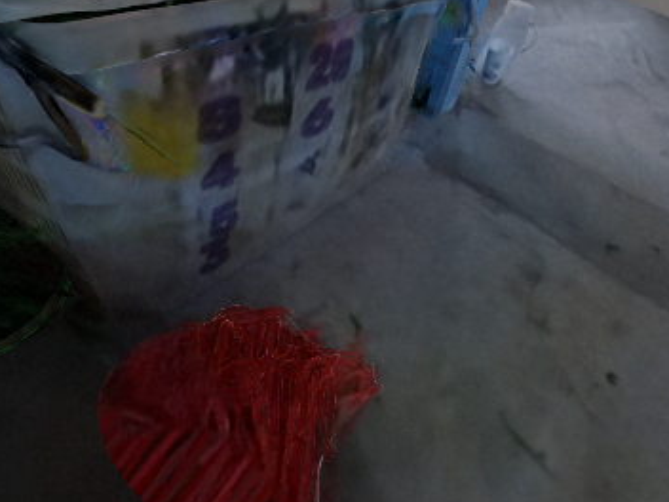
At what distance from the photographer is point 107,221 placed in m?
0.401

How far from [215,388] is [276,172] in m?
0.267

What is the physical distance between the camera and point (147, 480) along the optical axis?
36.2 centimetres

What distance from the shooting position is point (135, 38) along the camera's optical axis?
0.313m

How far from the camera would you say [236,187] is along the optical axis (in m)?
0.506

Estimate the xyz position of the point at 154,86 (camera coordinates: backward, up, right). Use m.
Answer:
(-0.359, 0.124, -0.135)

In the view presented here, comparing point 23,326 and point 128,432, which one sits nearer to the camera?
point 128,432

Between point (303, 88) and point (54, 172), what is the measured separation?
256 mm

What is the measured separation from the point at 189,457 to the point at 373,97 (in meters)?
0.514

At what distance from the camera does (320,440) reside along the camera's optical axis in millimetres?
420

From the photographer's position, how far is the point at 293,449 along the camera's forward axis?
1.310ft

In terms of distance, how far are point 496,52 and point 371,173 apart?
26.76 inches

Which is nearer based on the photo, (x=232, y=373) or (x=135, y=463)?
(x=135, y=463)

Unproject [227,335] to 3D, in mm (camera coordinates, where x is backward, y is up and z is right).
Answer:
(-464, -94, -111)

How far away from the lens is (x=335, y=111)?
1.872 ft

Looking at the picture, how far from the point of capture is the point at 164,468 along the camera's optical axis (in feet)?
1.213

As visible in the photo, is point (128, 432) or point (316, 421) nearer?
point (128, 432)
